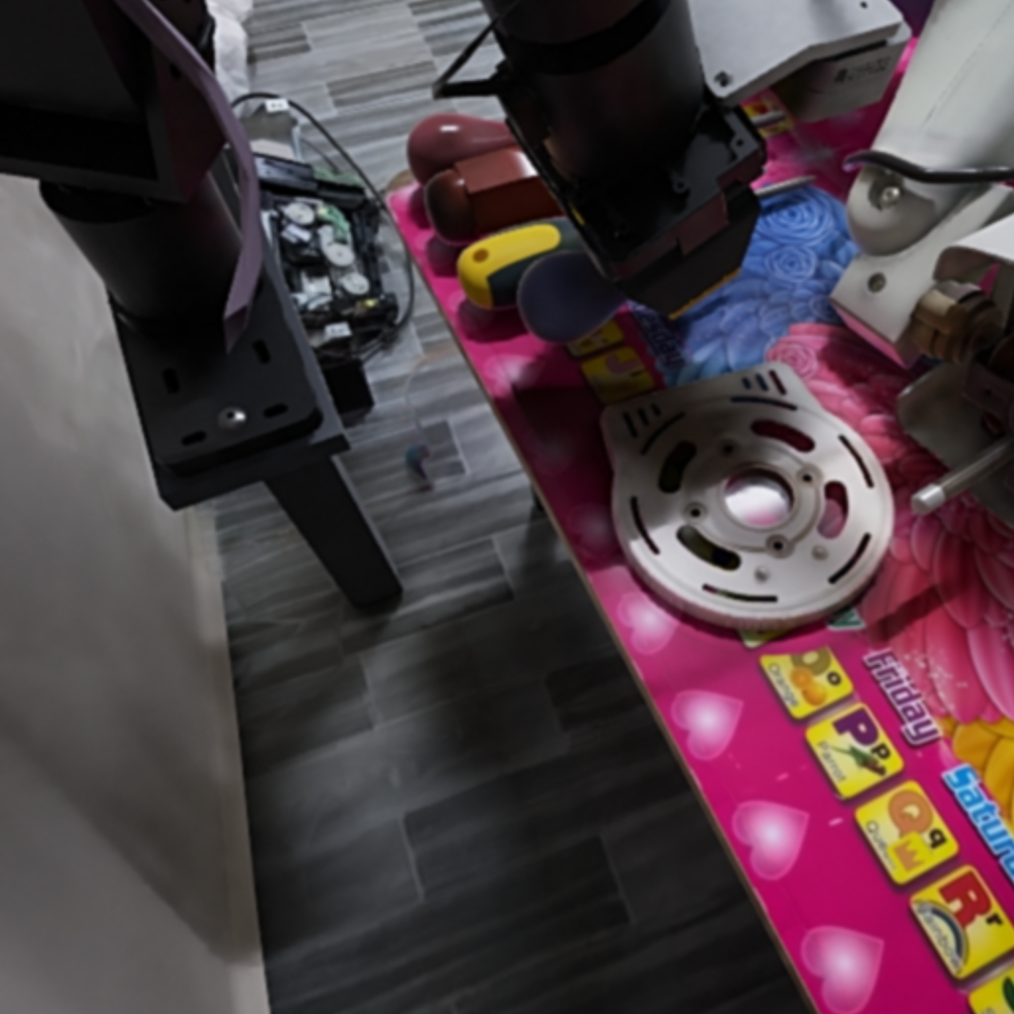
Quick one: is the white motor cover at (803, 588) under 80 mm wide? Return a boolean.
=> false
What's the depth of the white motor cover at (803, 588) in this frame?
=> approximately 307 mm
